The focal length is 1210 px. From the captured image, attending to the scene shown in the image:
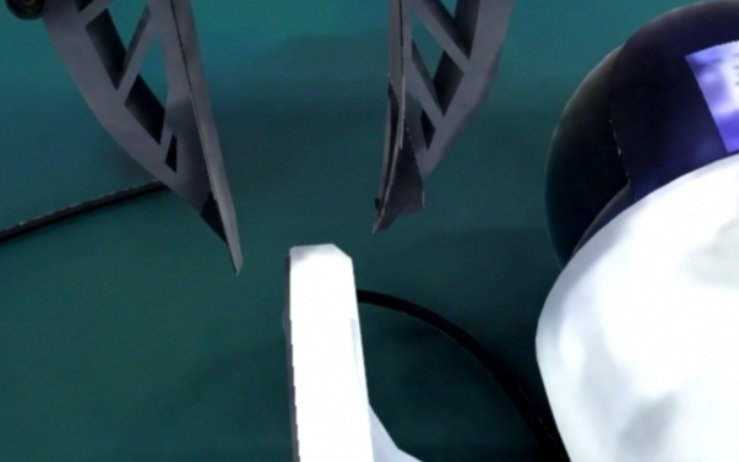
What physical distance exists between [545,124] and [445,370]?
0.113 meters

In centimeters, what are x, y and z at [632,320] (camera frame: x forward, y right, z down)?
(23.6, 5.1, 1.7)

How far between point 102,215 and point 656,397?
20.1 cm

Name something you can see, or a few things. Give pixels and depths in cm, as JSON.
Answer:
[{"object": "black cable", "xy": [90, 205], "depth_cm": 37.0}]

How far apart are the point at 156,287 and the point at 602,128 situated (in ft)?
0.467

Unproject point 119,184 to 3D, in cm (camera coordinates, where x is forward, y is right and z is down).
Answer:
(38.3, -7.9, -1.5)

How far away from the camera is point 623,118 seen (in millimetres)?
266

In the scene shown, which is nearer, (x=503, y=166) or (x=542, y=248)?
(x=542, y=248)

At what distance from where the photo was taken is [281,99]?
41.5 centimetres

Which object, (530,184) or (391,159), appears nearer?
(391,159)

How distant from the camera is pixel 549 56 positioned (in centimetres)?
43.6

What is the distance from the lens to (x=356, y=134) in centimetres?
40.3

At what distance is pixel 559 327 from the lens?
25.8 centimetres

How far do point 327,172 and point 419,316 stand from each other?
0.248 feet

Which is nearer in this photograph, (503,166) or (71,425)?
(71,425)

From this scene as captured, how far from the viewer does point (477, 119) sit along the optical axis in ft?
1.345

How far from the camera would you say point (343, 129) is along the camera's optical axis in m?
0.405

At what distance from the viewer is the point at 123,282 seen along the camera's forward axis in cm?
35.2
